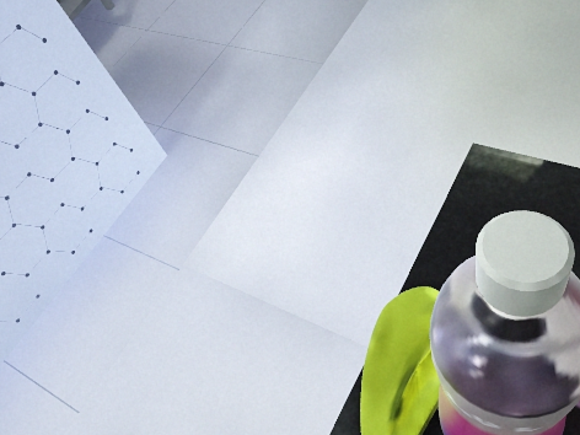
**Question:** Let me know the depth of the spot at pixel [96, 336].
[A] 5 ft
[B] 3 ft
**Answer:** A

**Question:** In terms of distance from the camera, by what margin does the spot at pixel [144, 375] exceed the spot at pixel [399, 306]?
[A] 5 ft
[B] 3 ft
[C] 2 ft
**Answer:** B

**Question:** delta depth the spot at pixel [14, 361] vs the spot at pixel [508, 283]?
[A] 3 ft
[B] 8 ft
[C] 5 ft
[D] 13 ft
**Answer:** C

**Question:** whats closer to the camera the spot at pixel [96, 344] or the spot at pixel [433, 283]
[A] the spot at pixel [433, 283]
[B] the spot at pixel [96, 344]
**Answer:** A

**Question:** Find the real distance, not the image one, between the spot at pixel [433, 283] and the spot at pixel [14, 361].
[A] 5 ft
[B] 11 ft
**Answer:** A

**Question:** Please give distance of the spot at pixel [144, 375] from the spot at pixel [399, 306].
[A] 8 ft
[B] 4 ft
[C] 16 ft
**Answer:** B

